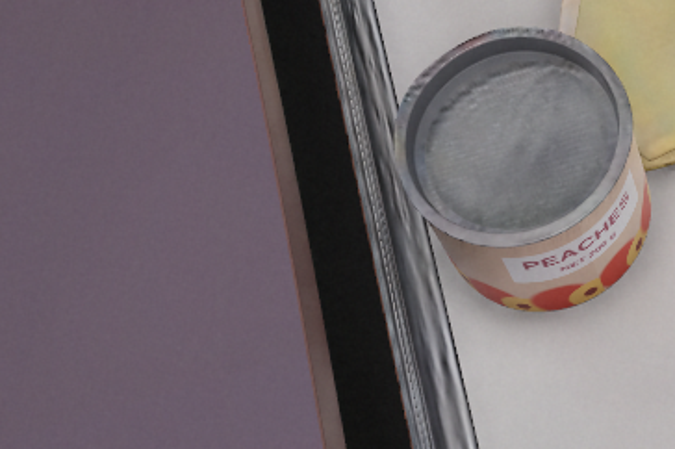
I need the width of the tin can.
I'd say 6.4 cm.
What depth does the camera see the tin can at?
52.2 cm from the camera.
